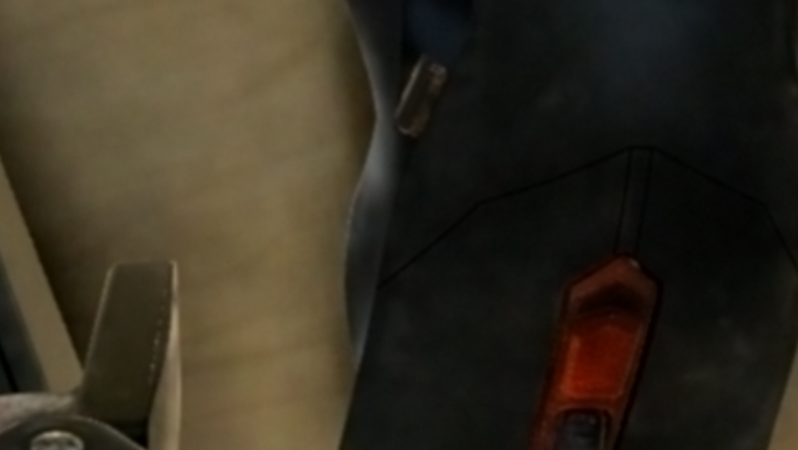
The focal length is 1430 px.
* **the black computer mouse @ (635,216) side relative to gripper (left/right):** Right
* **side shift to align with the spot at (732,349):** Right by 3 centimeters
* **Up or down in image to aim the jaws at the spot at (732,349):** Down
